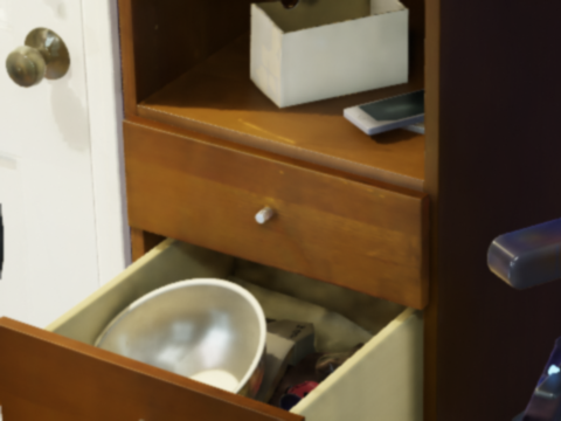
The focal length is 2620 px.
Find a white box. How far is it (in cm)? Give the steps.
Pixel: (338, 38)
Endpoints: (250, 53), (407, 53)
Size in the image = 407 - 250 = 157 px
True size ≈ 16.2 cm
Depth = focal length · true size / size in the image = 2620 · 16.2 / 157 = 270.3 cm
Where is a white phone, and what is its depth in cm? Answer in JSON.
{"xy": [376, 117], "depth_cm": 259.6}
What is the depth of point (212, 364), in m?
2.672
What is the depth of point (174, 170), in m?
2.649
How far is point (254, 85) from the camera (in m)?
2.698
